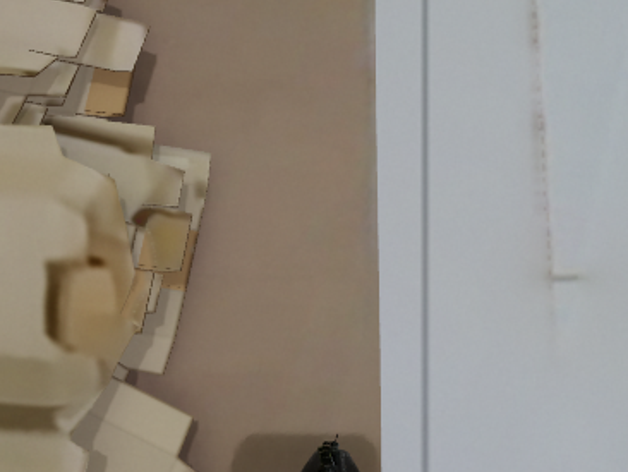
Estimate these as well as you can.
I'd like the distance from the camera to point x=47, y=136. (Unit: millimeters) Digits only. 164
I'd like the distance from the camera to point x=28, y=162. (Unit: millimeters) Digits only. 161
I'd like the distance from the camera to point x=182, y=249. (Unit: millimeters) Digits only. 159
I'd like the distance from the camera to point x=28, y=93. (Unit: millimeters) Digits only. 175
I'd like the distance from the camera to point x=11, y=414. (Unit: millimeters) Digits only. 129
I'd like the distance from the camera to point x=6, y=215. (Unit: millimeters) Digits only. 156
